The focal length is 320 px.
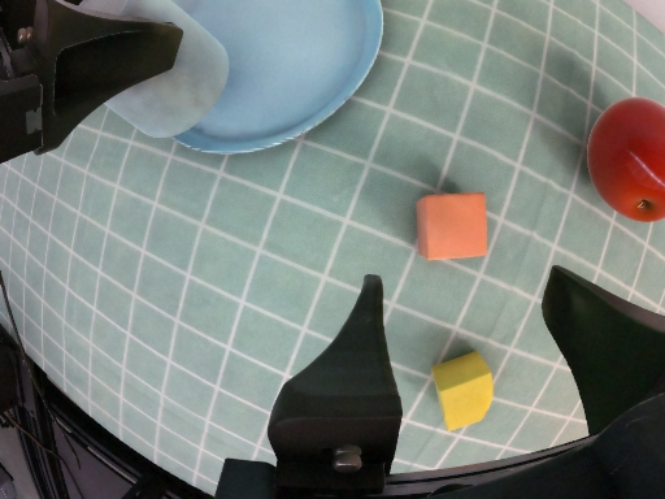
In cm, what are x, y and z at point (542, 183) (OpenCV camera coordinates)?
(14.2, -4.4, 18.2)

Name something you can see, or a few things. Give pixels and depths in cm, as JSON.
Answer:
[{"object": "yellow block", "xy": [455, 382], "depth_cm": 17.0}, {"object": "orange cube", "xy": [440, 229], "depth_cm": 16.1}]

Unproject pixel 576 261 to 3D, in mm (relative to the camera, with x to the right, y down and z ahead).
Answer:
(173, 9, 182)

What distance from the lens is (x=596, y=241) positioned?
0.587 feet

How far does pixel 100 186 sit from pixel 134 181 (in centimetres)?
4.1

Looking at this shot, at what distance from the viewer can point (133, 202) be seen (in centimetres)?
22.1

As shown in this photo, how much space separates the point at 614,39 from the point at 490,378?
0.299 metres

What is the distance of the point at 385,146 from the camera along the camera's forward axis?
195 mm

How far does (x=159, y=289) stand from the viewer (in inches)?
8.81

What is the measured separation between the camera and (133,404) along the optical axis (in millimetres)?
241

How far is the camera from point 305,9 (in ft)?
0.612

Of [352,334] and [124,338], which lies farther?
[124,338]

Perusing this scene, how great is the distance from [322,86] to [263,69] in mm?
46

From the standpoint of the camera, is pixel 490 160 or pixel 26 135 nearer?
pixel 26 135

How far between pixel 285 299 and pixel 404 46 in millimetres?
191

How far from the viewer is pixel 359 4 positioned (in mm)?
179

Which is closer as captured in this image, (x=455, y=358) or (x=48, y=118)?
(x=48, y=118)

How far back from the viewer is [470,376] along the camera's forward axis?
6.67 inches
